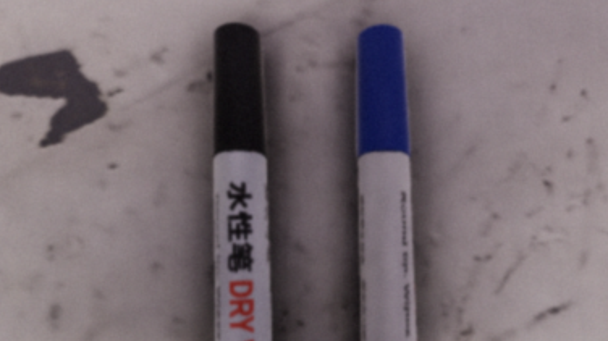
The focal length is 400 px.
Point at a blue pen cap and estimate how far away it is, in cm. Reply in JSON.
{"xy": [374, 134], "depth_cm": 9.9}
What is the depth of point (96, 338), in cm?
10.2
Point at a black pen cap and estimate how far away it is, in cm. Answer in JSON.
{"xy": [243, 75], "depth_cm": 10.0}
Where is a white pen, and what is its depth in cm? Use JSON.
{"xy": [235, 307], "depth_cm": 9.1}
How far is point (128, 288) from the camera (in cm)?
10.4
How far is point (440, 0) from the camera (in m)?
0.121
